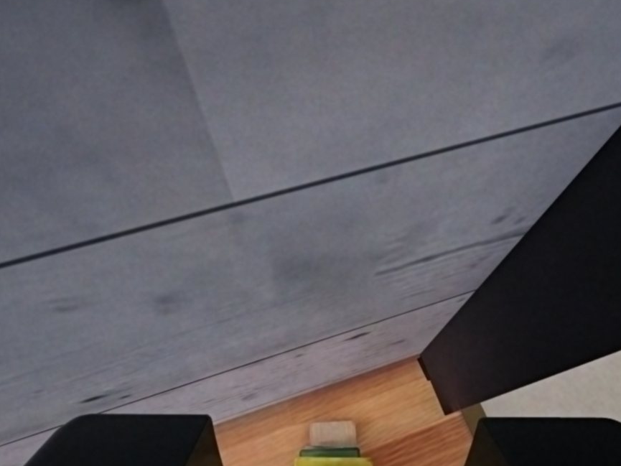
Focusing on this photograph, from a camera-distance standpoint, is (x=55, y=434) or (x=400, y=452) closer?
(x=55, y=434)

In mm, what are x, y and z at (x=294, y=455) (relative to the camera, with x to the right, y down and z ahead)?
(-10, 154, 237)

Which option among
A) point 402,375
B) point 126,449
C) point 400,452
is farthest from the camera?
point 402,375

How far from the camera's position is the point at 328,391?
10.17 inches

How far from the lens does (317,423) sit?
8.71 inches

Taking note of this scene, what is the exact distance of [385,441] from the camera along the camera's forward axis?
0.239m

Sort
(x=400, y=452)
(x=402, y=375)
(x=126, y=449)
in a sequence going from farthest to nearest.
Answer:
(x=402, y=375) > (x=400, y=452) > (x=126, y=449)

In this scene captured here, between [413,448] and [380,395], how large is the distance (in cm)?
3.8

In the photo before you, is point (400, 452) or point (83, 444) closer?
point (83, 444)

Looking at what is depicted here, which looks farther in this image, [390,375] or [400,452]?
[390,375]

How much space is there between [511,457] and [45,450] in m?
0.055

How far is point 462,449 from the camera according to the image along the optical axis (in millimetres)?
234

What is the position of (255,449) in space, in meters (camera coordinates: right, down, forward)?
(-0.037, 0.151, 0.240)

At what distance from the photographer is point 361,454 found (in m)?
0.236

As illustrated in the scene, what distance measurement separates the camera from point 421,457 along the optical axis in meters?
0.233

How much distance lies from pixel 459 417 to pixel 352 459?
0.156 meters

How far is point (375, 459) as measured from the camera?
23.4 cm

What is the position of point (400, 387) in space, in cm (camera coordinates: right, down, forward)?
(6.7, 11.7, 25.8)

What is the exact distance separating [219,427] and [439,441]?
0.152 metres

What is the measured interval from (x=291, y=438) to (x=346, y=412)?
0.042 m

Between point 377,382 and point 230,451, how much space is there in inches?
4.44

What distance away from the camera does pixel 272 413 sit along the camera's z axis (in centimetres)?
25.2

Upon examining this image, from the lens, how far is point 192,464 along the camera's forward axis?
0.137ft
